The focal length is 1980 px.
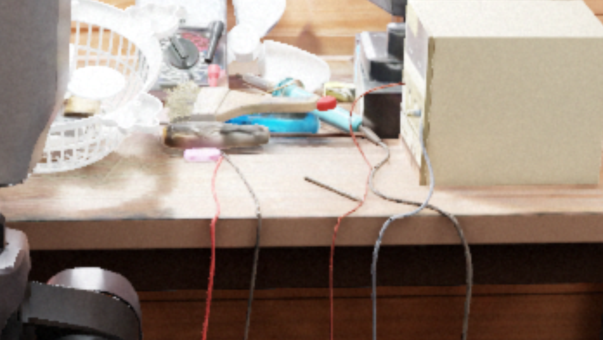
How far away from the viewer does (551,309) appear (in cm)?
251.0

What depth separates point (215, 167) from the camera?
204.6 cm

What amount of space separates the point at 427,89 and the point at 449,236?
150 millimetres

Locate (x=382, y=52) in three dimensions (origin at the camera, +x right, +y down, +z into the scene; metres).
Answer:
(0.089, -0.129, 2.177)

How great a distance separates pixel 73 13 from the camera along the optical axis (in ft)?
6.942

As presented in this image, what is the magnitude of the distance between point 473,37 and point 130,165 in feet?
1.243

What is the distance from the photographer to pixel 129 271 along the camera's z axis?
1.994m

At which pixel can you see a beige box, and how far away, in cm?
[517,84], 200.1 cm

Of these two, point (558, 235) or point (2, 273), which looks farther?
point (558, 235)

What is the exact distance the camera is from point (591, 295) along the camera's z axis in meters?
2.509

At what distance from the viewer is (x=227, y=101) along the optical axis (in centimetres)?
213.1

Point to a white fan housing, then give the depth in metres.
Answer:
[73, 115], 2.036 metres

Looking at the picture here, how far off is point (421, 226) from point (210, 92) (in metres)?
0.320

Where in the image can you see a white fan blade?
(255, 13)

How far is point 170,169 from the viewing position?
2047 mm

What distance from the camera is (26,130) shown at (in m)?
1.648

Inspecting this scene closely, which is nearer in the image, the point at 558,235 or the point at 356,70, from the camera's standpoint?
the point at 558,235

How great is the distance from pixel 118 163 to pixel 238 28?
284 mm

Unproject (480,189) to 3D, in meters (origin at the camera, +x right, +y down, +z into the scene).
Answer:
(0.184, 0.020, 2.028)

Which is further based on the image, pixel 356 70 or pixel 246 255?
pixel 356 70
